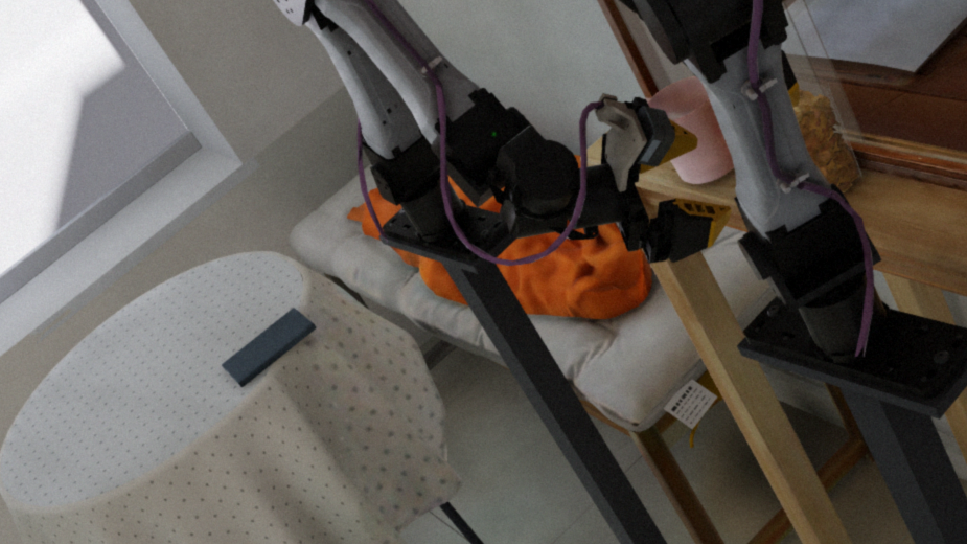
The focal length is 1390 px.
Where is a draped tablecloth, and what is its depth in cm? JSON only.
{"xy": [147, 492], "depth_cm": 210.9}
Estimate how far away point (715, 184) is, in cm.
147.5
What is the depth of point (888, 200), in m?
1.31
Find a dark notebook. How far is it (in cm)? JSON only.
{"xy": [290, 331], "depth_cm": 221.9}
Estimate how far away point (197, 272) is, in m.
2.60
